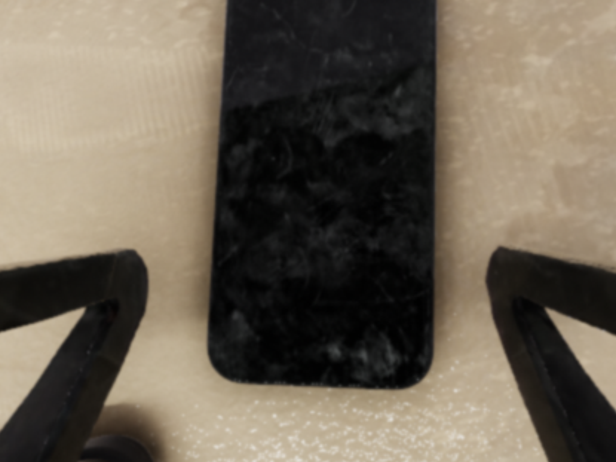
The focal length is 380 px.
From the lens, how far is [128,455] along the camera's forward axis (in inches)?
4.53

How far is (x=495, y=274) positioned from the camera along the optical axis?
0.295 ft

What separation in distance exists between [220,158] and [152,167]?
0.028 metres

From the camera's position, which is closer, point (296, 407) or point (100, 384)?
point (100, 384)

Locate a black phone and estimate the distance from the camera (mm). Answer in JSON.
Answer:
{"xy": [348, 48], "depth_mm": 126}

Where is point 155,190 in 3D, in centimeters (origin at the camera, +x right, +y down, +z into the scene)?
(-5.3, -1.4, 13.7)

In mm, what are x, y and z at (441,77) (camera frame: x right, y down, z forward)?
(48, -55, 134)

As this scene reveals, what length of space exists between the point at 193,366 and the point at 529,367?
0.100 meters

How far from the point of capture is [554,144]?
0.129 meters

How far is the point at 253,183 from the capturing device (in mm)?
125

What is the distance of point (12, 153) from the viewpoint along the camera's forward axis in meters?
0.142

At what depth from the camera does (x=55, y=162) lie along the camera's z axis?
0.460 ft

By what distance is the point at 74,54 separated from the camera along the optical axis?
0.474ft

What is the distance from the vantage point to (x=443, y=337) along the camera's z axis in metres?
0.124

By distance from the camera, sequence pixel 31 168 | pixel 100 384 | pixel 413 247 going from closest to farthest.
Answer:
pixel 100 384
pixel 413 247
pixel 31 168

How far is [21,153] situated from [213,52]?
2.99 inches

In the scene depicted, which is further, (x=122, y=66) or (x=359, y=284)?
(x=122, y=66)

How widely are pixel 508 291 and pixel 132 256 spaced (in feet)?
0.291
